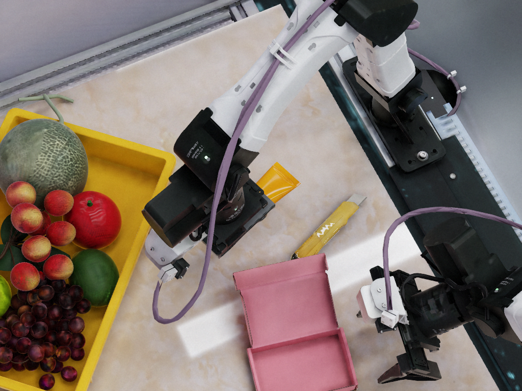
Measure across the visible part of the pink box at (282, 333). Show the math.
Real span ≈ 12.2 cm
Endpoints: (249, 341), (337, 322)
Apparent span = √((337 − 249)² + (341 − 322)²) = 90 px
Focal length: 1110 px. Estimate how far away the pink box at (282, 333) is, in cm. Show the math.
Distance from the camera = focal length × real span ÷ apparent span = 1110 × 12.2 ÷ 90 = 150.5 cm
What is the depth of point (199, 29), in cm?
171.0
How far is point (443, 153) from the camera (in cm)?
158.5
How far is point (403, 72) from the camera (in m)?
1.44
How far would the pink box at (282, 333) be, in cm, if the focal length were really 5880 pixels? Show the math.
Distance from the camera = focal length × real span ÷ apparent span = 5880 × 12.2 ÷ 90 = 797.1 cm
